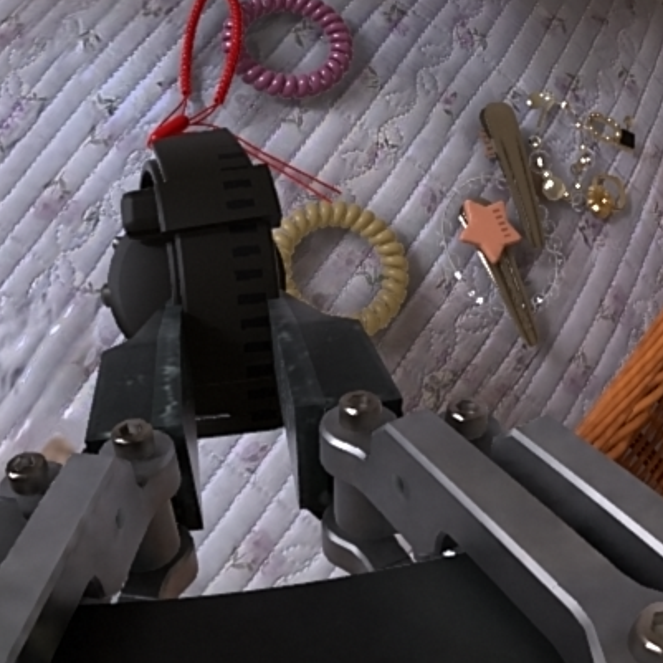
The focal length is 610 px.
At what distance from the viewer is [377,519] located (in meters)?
0.077

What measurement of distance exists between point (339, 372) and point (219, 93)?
0.167 meters

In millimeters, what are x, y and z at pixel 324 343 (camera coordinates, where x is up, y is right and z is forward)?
(-2, -1, 99)

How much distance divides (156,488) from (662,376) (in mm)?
177

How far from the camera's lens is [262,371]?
124 millimetres

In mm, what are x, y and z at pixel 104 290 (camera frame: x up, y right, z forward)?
(11, -62, 159)

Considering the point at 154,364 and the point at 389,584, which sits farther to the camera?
the point at 154,364

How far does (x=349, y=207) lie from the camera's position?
0.227 metres

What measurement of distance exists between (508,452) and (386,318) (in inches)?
6.43

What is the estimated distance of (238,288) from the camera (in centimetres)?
12.1

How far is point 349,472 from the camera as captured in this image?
0.238 feet

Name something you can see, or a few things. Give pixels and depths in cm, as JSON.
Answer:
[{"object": "red cord bracelet", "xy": [177, 129], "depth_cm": 21.2}, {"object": "metallic hair clip", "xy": [505, 143], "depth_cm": 23.7}, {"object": "purple coil hair tie", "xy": [344, 42], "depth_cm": 24.1}, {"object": "cream coil hair tie", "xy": [303, 225], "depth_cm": 22.2}]

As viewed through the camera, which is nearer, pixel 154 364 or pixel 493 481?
pixel 493 481

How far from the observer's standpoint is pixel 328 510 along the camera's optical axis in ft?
0.278

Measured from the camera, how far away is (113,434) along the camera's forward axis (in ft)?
0.224

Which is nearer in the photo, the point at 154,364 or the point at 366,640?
the point at 366,640

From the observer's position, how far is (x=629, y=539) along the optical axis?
49 mm

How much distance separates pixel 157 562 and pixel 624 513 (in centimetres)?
5.6
